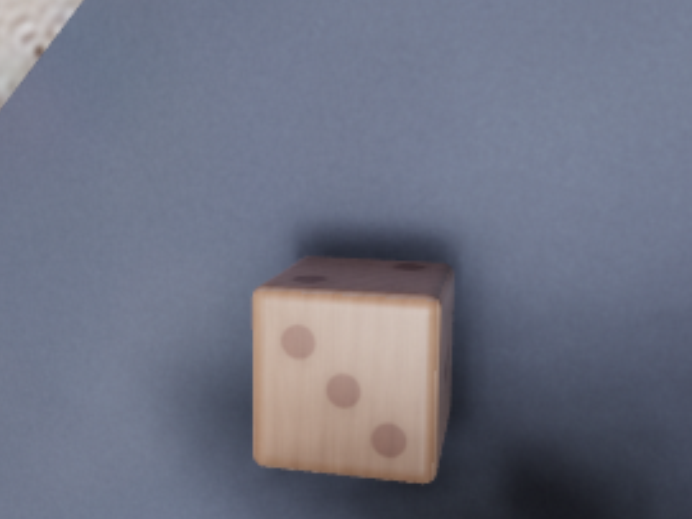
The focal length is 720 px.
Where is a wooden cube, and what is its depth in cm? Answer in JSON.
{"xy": [358, 333], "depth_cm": 10.8}
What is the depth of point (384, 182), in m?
0.134
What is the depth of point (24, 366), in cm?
15.4
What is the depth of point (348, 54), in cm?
13.3
